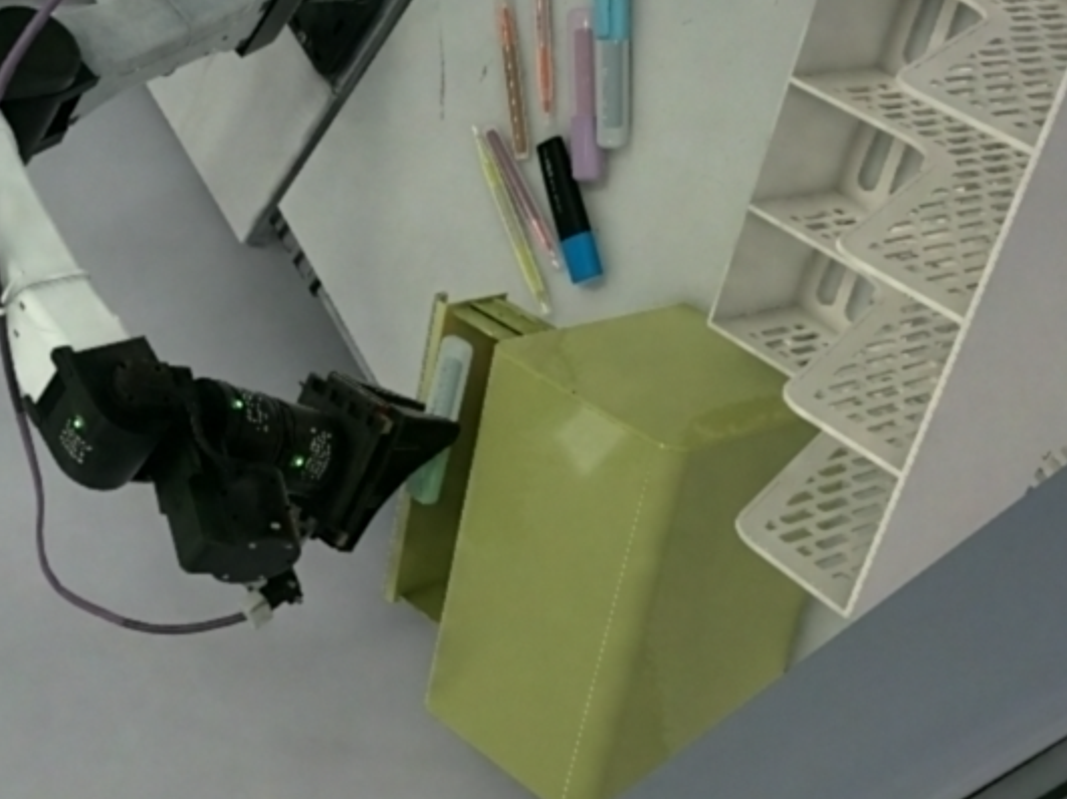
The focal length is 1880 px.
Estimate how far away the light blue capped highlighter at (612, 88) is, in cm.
127.1
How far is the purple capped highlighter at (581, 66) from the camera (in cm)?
128.3
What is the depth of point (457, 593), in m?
1.275
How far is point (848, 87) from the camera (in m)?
1.111
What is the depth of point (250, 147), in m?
1.635
